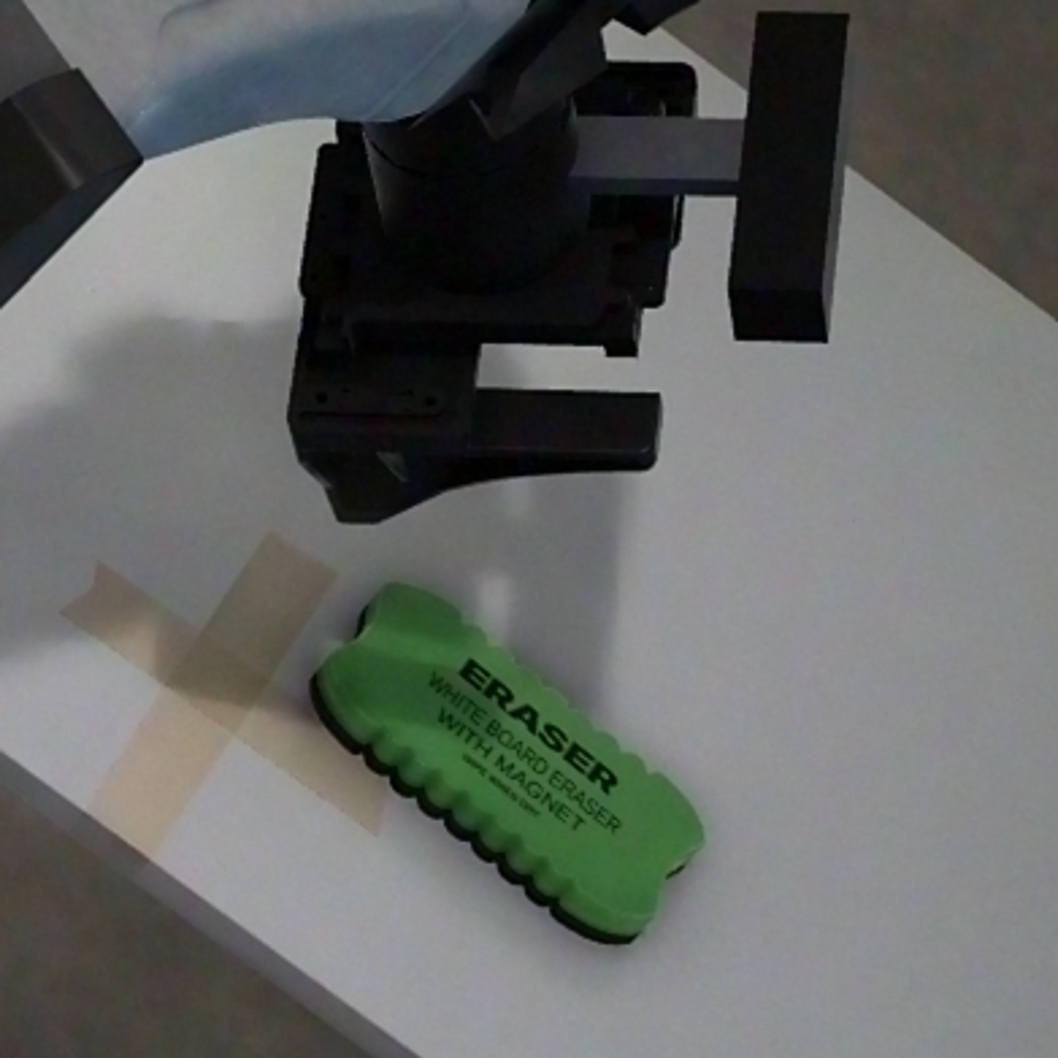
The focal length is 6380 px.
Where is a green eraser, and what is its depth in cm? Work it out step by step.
Position in the image: (404, 675)
Edges: (354, 641), (661, 889)
Size in the image = √((661 - 354)² + (889 - 641)²) = 395 px
Real size ≈ 12.0 cm
Depth = focal length × real size / size in the image = 6380 × 12.0 / 395 = 193.8 cm
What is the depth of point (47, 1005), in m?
2.740
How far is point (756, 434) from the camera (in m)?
2.063
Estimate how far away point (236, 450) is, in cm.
197.9
